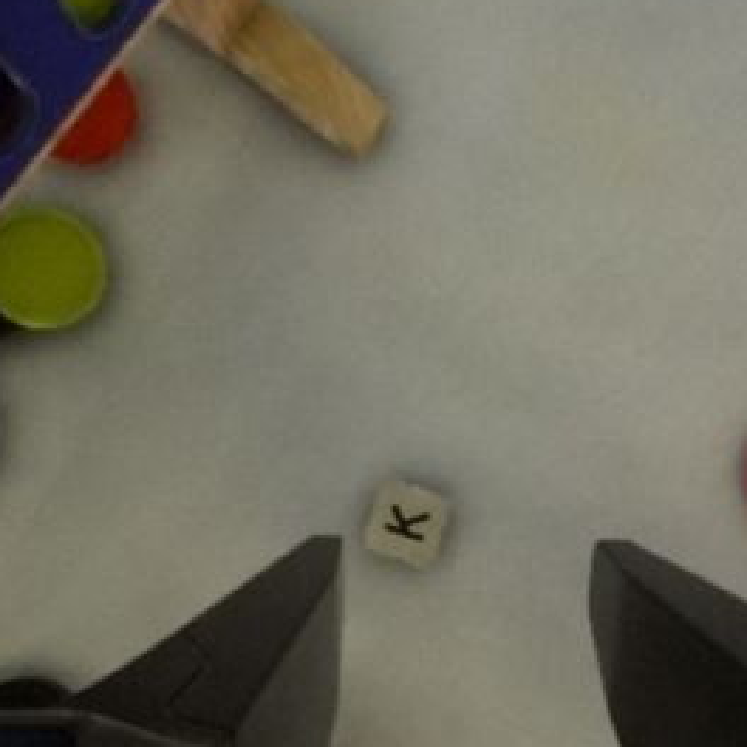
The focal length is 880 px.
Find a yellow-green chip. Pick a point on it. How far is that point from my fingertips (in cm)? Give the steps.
Where the fingertips would meet: pixel (467, 577), depth: about 11.3 cm
Yellow-green chip: pixel (60, 278), depth: about 23.9 cm
Forward = object depth - fingertip depth = 23.9 - 11.3 = 12.6 cm
Right of the fingertips: about -10.0 cm
Down from the fingertips: about -6.4 cm
Straight-line distance = sqrt(forward^2 + right^2 + down^2) = sqrt(12.6^2 + (-10.0)^2 + (-6.4)^2) = 17.3 cm
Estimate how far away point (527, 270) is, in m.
0.24
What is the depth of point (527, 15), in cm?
24.6
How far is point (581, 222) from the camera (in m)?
0.24
